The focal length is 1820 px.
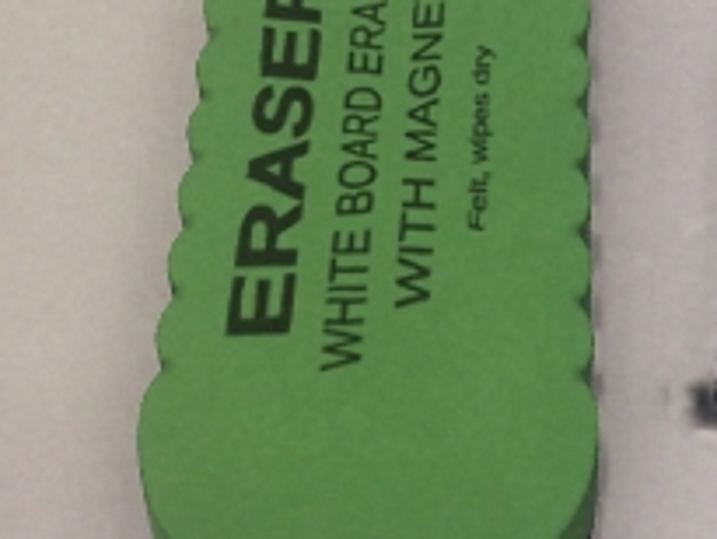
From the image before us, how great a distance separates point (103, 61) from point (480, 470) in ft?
0.31

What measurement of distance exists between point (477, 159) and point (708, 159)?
1.56 inches

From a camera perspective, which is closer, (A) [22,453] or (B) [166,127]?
(A) [22,453]

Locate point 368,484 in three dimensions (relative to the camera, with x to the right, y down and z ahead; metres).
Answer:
(0.001, 0.024, 0.205)

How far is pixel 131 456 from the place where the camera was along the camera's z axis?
0.23m

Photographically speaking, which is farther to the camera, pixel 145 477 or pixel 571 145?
pixel 571 145

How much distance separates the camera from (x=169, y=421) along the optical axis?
0.21m

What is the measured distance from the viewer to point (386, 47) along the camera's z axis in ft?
0.79

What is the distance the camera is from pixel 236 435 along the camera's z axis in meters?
0.21

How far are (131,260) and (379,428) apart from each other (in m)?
0.05

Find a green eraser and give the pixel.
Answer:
(361, 148)

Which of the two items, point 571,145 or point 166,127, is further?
point 166,127

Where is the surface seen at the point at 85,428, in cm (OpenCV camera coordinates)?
(-3.4, 2.0, 23.3)

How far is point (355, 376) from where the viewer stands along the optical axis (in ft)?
0.70

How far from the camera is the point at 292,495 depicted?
0.20m

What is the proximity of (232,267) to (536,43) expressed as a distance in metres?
0.05

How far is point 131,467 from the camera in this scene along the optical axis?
0.754ft

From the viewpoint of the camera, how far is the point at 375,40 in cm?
24.2
